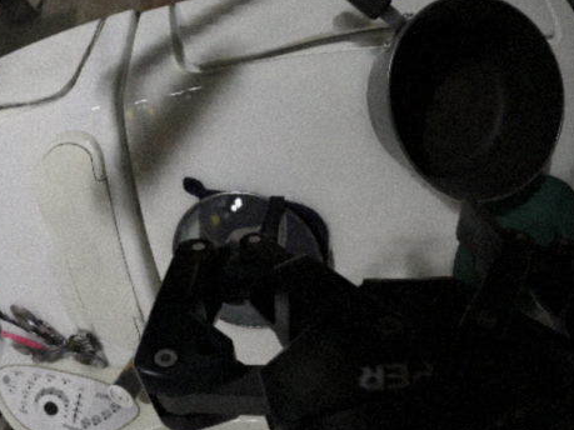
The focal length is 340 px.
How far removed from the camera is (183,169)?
399 millimetres

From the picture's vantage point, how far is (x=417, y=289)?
0.094m

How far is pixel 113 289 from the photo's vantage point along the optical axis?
44.6cm

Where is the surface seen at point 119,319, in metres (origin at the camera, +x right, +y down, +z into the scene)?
(-0.247, 0.160, 0.456)

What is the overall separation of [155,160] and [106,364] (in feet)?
1.218

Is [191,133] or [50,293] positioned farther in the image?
[50,293]

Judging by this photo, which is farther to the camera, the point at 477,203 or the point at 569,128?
the point at 569,128

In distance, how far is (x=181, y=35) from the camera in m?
0.386

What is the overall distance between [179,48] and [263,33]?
0.117 metres

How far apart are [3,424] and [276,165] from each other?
125.4 cm

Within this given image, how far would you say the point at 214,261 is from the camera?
0.110 meters

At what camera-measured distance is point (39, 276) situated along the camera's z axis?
462 millimetres

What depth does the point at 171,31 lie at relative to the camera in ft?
1.296

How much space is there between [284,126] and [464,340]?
1.101ft

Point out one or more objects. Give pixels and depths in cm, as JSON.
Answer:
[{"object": "white washing machine", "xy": [11, 74], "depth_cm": 40.9}, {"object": "black pot", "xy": [467, 138], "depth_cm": 36.0}]

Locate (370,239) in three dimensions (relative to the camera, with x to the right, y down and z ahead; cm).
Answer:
(10.2, 3.1, 41.4)

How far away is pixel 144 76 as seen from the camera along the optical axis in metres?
0.380

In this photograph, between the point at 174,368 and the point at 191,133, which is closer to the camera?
the point at 174,368
